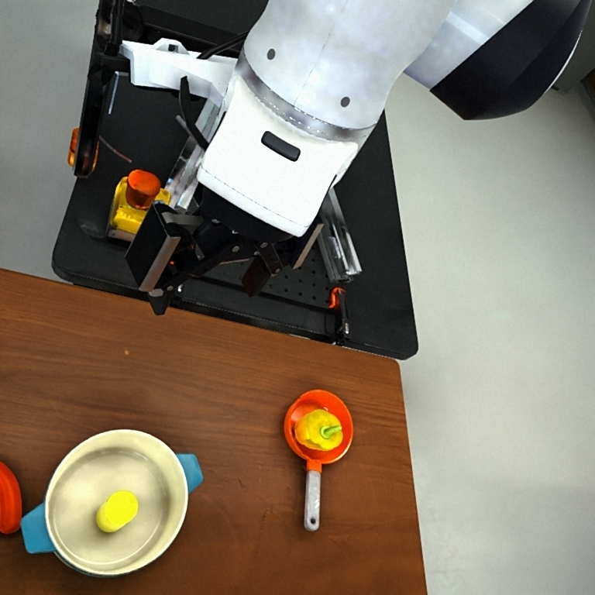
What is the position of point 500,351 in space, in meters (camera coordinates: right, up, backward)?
(0.770, -0.204, -1.861)

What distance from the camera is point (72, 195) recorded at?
67.8cm

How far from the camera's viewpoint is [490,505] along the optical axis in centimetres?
148.4

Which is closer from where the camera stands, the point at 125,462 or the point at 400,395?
the point at 125,462

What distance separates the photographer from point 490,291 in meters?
2.013

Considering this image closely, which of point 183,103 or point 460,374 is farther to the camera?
point 460,374

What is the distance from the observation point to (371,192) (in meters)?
1.001

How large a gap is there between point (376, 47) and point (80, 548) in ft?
1.557

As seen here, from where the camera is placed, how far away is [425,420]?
1527mm

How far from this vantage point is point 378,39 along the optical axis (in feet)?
0.731

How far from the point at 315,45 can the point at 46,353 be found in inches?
17.21

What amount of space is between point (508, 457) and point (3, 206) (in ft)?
5.443

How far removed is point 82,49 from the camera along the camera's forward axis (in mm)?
1603

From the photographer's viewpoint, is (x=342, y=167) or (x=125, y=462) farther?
(x=125, y=462)

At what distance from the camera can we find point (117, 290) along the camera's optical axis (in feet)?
2.155

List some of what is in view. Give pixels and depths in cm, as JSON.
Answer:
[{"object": "white pot", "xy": [108, 552], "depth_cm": 46.0}, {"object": "yellow cylinder", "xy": [111, 515], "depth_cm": 42.6}, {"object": "yellow bell pepper", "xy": [326, 438], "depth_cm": 56.1}]

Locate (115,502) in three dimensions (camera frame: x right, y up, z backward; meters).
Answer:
(-0.159, -0.180, -0.431)

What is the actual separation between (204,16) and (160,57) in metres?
0.856
